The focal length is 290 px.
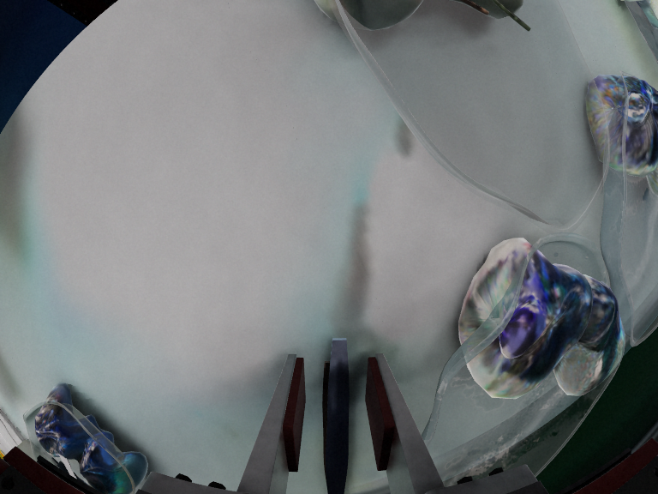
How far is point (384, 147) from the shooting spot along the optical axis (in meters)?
0.108

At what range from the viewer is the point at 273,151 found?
0.108 m

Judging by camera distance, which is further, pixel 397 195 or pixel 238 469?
pixel 238 469

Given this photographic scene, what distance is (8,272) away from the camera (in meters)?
0.115

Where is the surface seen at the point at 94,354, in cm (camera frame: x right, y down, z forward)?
(-14.0, 6.4, 12.2)

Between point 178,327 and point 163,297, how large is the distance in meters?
0.016

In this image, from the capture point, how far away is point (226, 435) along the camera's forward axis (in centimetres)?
12.8

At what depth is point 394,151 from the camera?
4.25 inches

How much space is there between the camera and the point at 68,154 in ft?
0.345

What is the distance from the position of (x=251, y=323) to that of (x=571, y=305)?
0.131 meters

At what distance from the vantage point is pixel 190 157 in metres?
0.107

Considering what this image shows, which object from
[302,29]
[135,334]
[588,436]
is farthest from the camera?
[588,436]

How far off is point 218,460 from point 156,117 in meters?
0.191

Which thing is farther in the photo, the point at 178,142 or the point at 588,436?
the point at 588,436

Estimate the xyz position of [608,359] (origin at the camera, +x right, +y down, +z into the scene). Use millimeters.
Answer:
(129, 52, 79)

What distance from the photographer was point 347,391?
11.8 cm

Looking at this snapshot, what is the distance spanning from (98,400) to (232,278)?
0.472 ft
